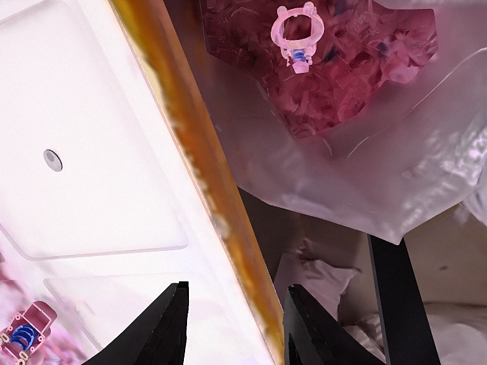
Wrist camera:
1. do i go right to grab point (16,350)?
no
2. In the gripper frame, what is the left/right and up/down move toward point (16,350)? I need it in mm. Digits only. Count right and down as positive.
-183, 157
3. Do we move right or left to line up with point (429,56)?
right
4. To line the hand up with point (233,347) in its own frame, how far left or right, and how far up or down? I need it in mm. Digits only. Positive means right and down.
-5, 137
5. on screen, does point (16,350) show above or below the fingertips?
below
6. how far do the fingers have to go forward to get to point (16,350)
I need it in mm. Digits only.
101
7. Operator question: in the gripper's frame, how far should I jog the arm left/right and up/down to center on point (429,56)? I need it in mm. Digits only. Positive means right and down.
242, -55
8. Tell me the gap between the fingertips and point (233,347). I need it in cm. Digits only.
16.3
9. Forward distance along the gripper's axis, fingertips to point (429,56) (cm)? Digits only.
35.4
